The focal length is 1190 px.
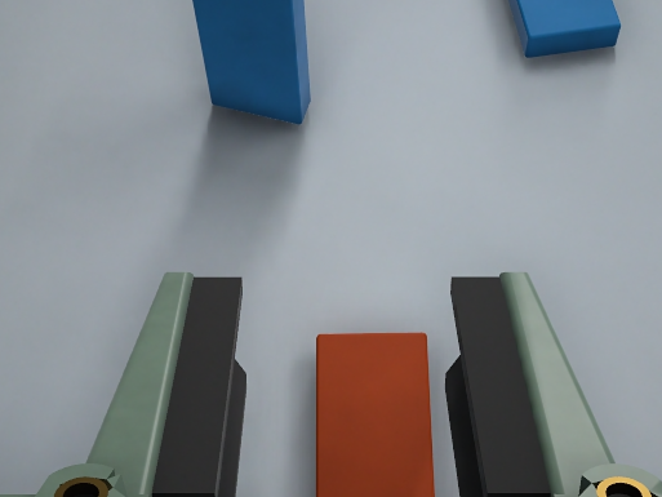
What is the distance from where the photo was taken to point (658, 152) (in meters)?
0.248

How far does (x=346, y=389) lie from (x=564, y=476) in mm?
77

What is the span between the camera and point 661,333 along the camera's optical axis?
0.745 ft

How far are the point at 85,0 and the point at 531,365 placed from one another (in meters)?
0.157

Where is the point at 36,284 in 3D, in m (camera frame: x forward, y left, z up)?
(0.236, 0.058, -0.007)

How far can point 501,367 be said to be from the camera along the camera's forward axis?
0.535 ft

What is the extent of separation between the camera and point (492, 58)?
10.29 inches

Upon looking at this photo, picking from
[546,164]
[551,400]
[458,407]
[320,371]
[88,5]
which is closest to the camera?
[551,400]

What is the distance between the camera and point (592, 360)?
0.737ft

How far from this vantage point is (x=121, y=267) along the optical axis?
0.237 m

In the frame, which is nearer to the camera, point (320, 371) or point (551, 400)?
point (551, 400)

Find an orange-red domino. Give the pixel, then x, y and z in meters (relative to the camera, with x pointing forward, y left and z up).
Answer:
(385,461), at (0.208, -0.009, -0.037)

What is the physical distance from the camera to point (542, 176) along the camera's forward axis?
246mm

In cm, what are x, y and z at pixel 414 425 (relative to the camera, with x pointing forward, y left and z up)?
(21.1, -1.5, -3.1)

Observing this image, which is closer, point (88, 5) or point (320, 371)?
point (320, 371)

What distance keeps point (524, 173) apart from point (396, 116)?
30 millimetres

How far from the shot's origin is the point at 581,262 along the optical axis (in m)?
0.235

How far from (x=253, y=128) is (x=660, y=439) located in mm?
104

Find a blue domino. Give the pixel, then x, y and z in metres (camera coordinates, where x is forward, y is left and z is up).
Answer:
(249, 27), at (0.229, 0.016, 0.043)
